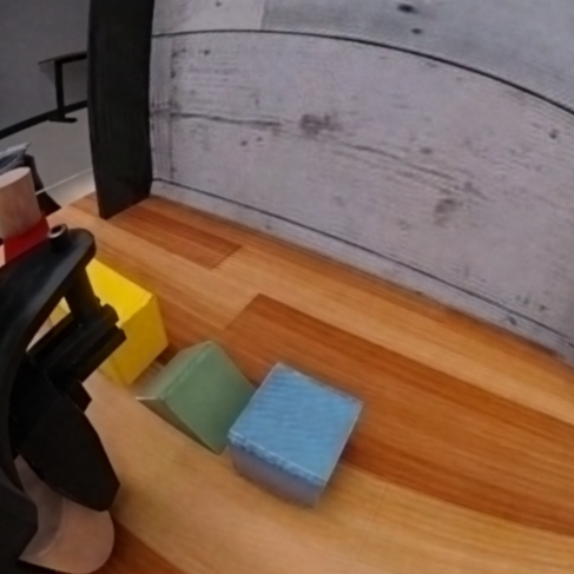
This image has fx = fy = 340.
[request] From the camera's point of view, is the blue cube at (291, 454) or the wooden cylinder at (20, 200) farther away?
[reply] the wooden cylinder
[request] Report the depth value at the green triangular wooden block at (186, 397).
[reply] about 4.1 inches
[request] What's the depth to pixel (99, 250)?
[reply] about 7.4 inches
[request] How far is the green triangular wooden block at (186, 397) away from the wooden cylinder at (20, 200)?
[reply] about 5.6 inches
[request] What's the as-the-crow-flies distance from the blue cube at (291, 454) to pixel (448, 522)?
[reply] about 2.6 inches
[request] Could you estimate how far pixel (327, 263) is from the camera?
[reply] about 7.6 inches
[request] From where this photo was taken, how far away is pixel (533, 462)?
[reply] about 3.9 inches
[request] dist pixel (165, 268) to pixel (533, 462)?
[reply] about 8.1 inches
